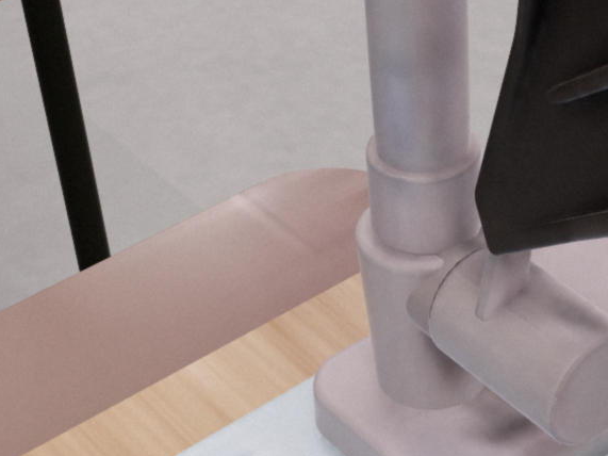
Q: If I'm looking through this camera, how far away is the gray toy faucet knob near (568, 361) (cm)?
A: 29.0 cm
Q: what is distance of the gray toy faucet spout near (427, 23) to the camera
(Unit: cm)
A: 28.7 cm
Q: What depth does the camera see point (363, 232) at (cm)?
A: 32.4 cm
